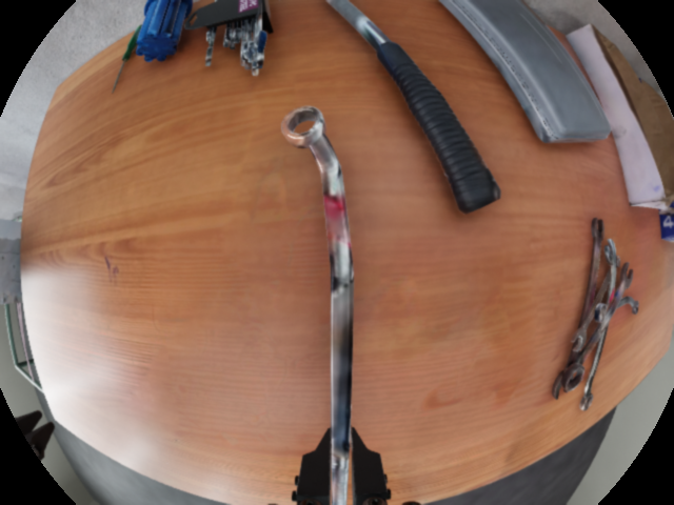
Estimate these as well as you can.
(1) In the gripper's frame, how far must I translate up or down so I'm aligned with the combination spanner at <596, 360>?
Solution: 0.5 in down.
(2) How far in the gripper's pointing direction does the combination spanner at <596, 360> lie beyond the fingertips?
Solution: About 1.0 in.
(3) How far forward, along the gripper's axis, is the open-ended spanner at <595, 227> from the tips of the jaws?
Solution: About 1.0 in.
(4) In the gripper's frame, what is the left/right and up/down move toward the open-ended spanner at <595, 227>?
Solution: 10.0 in to the right; 5.1 in up.
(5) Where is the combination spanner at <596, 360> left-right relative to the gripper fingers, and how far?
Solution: 11.1 in to the right.
